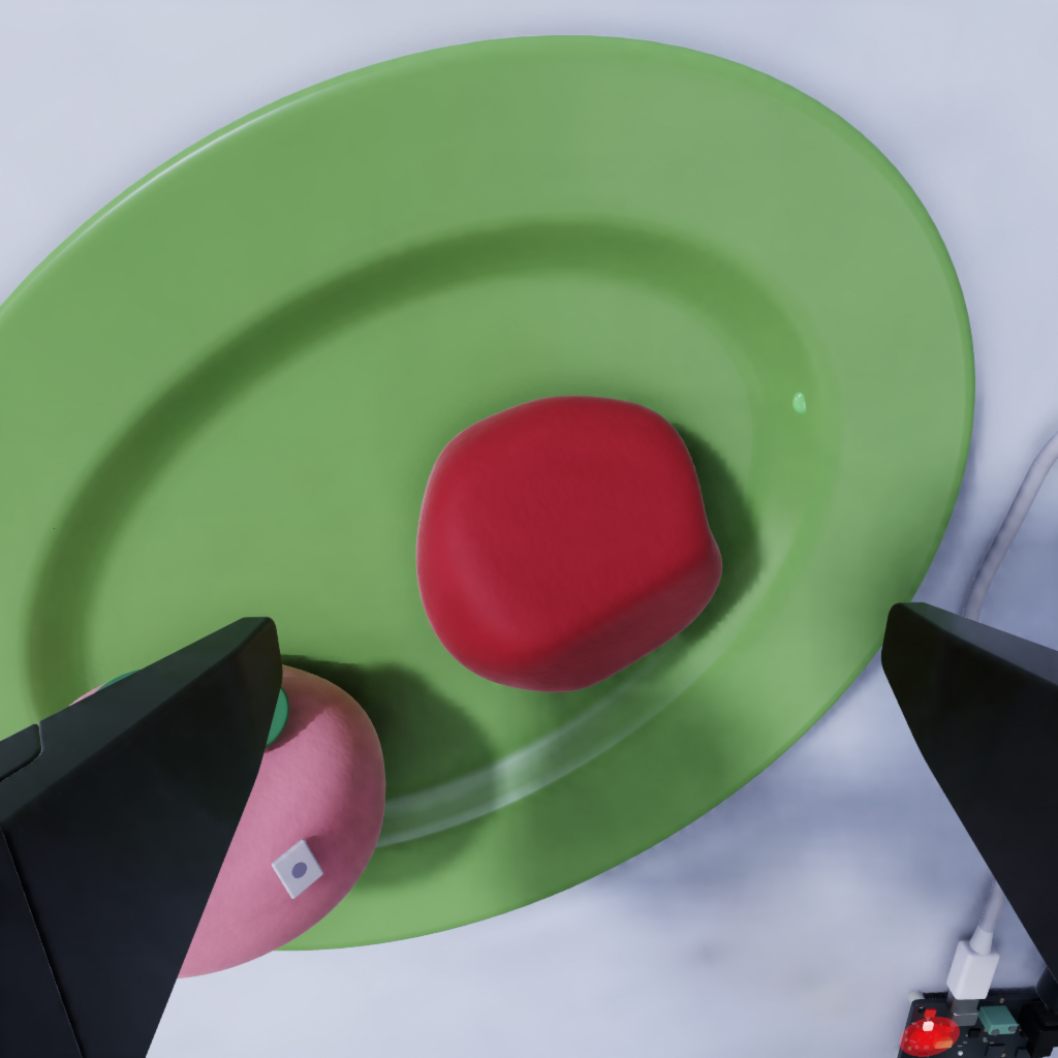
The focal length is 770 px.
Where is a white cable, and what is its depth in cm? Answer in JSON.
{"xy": [971, 987], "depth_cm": 22.2}
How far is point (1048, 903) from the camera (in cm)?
8.2
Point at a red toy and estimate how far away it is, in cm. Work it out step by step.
Position in the image: (556, 546)
Endpoints: (418, 586), (702, 501)
Apparent size = √((702 − 418)² + (586 − 501)²) = 296 px
Real size ≈ 4.9 cm
Distance from the camera = focal length × real size ÷ apparent size = 770 × 4.9 ÷ 296 = 12.7 cm
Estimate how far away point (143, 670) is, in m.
0.088
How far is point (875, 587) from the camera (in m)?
0.156
